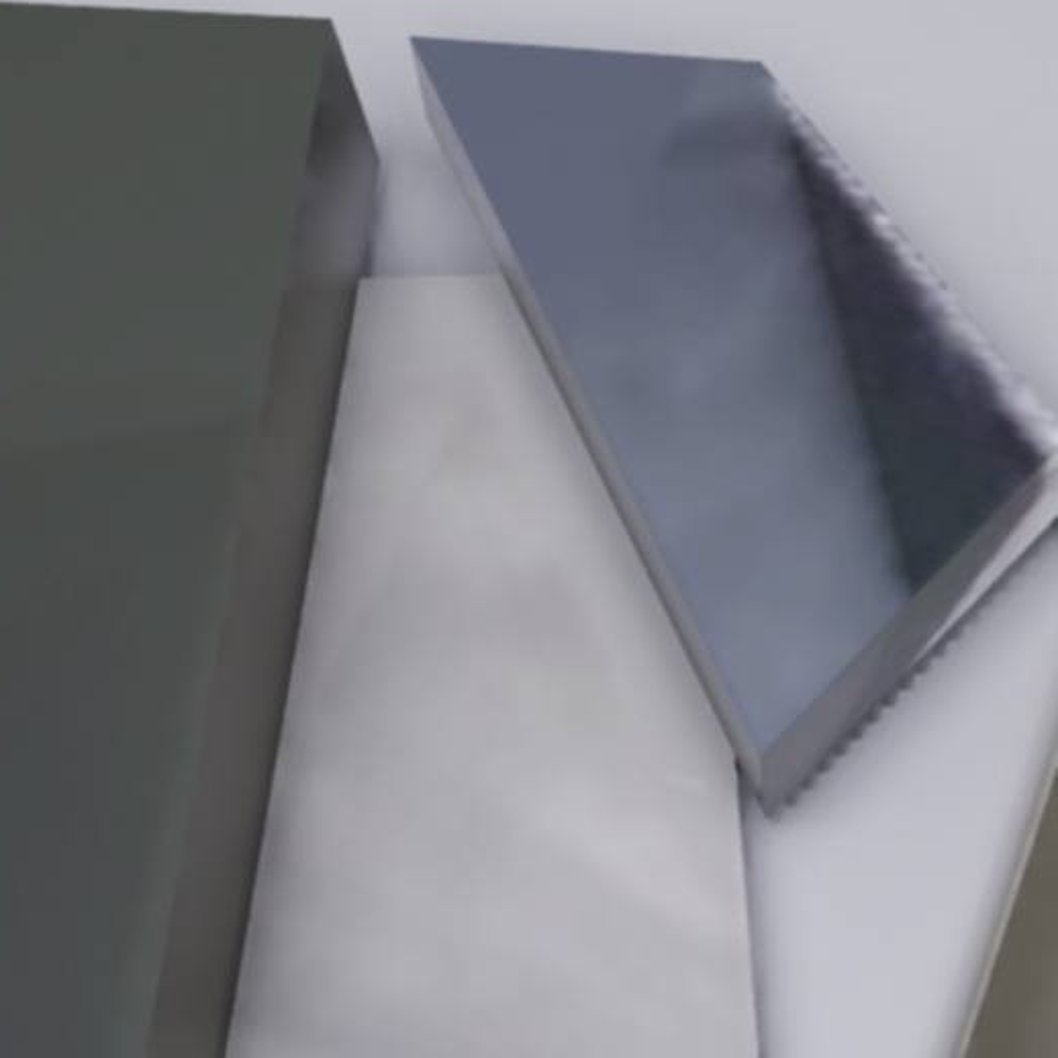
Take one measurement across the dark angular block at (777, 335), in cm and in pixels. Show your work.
Physical size ≈ 5.8 cm
Edge pixels: (578, 432), (927, 263)
Apparent size = √((927 − 578)² + (432 − 263)²) = 388 px
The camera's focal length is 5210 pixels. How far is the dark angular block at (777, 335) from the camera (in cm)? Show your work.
Distance from the camera = focal length × physical size / apparent size = 5210 × 5.8 / 388 = 77.9 cm
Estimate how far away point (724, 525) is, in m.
0.760
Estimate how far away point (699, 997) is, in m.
0.765
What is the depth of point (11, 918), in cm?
72.8
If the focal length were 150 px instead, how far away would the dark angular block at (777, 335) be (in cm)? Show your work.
Distance from the camera = focal length × physical size / apparent size = 150 × 5.8 / 388 = 2.2 cm
